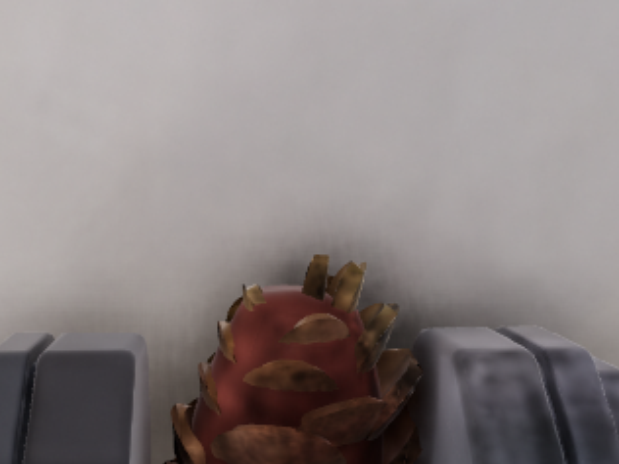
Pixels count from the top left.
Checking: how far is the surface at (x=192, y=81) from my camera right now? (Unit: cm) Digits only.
12.7
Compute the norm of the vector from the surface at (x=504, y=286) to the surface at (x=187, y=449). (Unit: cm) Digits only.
5.0
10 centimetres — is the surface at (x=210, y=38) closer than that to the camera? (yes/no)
No.
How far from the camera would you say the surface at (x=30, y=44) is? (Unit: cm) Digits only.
12.3
